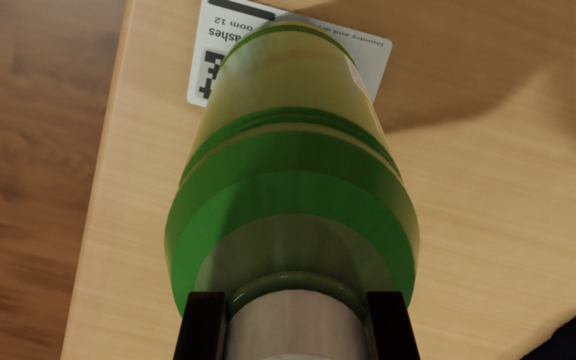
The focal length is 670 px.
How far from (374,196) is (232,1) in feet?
0.570

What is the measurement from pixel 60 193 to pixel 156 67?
0.575 m

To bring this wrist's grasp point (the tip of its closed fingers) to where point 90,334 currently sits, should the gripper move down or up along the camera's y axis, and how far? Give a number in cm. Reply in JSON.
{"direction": "down", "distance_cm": 5.6}

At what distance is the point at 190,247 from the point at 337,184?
3.6cm

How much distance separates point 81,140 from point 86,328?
1.554ft

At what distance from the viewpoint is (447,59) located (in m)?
0.307

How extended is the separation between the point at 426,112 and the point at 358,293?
0.638ft

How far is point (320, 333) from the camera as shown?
0.378 feet

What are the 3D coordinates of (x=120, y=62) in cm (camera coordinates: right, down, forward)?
(-7.8, -5.5, 30.9)

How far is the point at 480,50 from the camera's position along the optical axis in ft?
1.002

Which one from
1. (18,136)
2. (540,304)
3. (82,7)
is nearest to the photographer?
(540,304)

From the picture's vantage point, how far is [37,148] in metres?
0.810

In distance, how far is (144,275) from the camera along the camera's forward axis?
0.357m

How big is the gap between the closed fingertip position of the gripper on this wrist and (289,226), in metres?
0.021

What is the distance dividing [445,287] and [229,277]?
9.53 inches

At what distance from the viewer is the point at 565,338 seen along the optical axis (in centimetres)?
36.0

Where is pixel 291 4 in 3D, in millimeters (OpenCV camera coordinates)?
(1, -78, 298)

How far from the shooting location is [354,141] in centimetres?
16.0

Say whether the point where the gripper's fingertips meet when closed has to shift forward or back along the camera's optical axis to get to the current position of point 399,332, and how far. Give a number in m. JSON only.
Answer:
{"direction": "back", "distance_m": 0.018}

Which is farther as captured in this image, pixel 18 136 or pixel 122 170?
pixel 18 136

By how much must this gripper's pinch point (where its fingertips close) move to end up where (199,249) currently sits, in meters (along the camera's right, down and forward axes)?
(-0.021, -0.016, 0.011)

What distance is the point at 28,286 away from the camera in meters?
0.892

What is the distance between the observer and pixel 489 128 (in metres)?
0.321

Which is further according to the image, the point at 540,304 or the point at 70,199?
the point at 70,199

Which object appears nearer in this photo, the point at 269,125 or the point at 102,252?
the point at 269,125

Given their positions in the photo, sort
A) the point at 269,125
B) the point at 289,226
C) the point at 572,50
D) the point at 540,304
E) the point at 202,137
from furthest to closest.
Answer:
1. the point at 540,304
2. the point at 572,50
3. the point at 202,137
4. the point at 269,125
5. the point at 289,226

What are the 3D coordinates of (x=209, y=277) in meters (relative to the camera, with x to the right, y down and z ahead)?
(-0.017, 0.021, 0.143)
